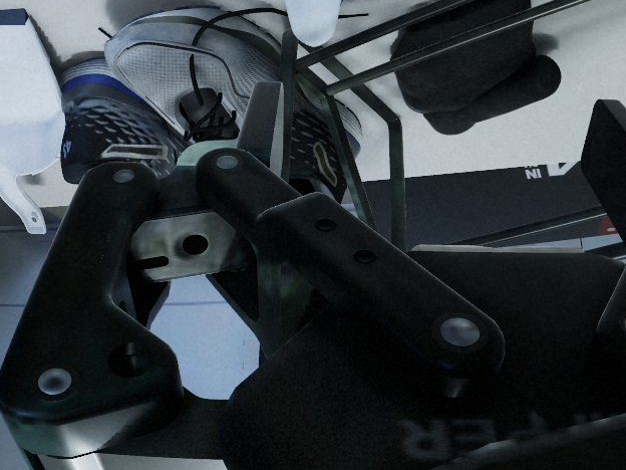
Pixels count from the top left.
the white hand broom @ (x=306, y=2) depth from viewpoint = 38.4 cm.
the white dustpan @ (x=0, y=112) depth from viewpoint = 63.9 cm.
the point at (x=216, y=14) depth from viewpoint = 48.0 cm.
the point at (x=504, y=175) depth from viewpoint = 148.2 cm.
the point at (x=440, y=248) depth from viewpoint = 10.4 cm.
